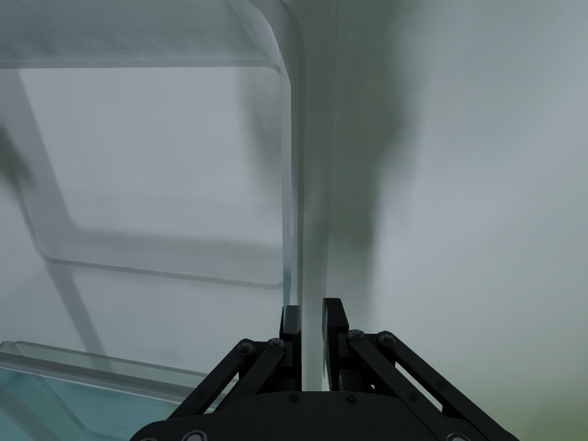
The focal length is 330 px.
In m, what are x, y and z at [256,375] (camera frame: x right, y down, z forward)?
(-0.011, 0.046, 0.098)

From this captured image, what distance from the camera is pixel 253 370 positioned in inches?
3.91

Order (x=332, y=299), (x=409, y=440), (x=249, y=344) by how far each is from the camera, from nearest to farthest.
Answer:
(x=409, y=440) → (x=249, y=344) → (x=332, y=299)

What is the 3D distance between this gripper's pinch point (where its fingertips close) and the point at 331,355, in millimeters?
32

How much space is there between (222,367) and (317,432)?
3.7 centimetres

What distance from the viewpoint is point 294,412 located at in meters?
0.082

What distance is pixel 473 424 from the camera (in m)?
0.079

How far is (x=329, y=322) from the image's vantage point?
12.1cm

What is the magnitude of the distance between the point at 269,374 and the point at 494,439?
0.058 meters

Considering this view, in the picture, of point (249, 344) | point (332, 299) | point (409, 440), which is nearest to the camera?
point (409, 440)

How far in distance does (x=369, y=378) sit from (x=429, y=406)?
2.6 centimetres

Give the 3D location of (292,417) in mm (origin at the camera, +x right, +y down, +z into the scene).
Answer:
(0, 48, 80)

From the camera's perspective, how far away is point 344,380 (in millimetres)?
98

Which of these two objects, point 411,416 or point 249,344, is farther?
point 249,344

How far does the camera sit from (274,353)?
0.106 metres

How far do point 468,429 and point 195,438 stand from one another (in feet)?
0.209

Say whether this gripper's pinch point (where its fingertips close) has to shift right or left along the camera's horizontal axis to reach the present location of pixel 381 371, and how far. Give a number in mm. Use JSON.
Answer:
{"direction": "right", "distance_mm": 18}

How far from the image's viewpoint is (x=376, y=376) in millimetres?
94

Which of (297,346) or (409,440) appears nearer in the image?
(409,440)

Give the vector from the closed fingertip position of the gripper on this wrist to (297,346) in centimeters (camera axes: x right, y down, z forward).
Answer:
(-0.6, 0.4, -2.5)

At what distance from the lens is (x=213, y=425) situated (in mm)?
78

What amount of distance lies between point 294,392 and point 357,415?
1.7cm

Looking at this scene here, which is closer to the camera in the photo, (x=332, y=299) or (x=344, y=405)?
(x=344, y=405)

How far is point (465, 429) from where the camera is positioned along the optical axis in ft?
0.256

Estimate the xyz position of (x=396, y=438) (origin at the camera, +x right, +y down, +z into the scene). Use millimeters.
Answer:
(24, 50, 76)

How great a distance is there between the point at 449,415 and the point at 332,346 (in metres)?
0.040
